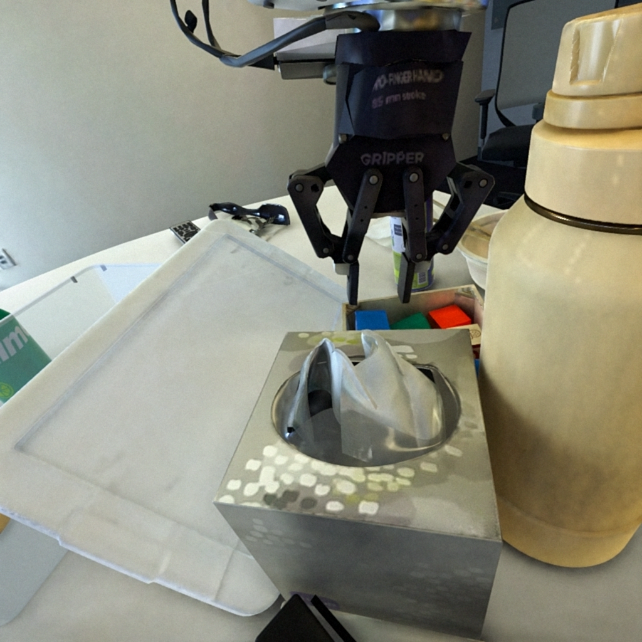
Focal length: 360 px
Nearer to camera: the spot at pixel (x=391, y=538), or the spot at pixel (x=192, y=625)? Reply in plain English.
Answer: the spot at pixel (x=391, y=538)
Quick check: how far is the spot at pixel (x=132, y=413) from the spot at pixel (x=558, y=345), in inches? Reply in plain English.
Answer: Straight line: 10.1 inches.
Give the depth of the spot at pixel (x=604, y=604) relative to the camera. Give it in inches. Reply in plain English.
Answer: Looks like 7.7 inches.
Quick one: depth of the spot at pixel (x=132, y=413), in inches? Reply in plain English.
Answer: Depth: 10.0 inches.
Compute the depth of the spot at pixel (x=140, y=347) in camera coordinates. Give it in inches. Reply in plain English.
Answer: 11.3 inches, roughly.
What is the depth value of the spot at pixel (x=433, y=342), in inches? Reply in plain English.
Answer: 7.8 inches or so.
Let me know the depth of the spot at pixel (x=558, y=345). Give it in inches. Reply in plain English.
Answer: Depth: 5.0 inches.
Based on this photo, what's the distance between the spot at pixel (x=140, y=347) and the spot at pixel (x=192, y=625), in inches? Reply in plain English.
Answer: 7.5 inches
